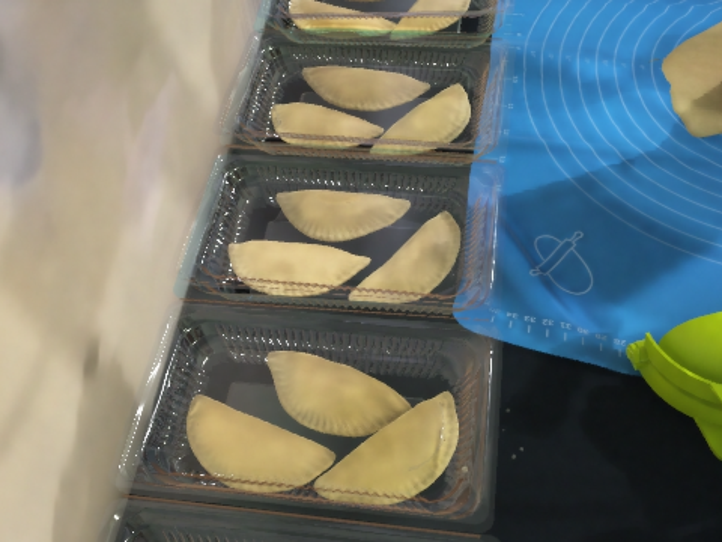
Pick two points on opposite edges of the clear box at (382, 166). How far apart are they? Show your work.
Physical size ~ 18.6 cm
Edges: (213, 152), (503, 177)
Size in pixels = sqrt((503 - 213)**2 + (177 - 152)**2) = 291 px
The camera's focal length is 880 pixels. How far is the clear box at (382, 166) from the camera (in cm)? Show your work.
Depth = focal length * physical size / size in pixels = 880 * 18.6 / 291 = 56.2 cm
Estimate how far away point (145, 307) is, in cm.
48.3
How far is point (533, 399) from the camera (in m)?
0.477
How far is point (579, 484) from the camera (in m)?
0.446
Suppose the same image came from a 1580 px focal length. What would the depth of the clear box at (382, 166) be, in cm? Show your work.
Depth = focal length * physical size / size in pixels = 1580 * 18.6 / 291 = 101.0 cm
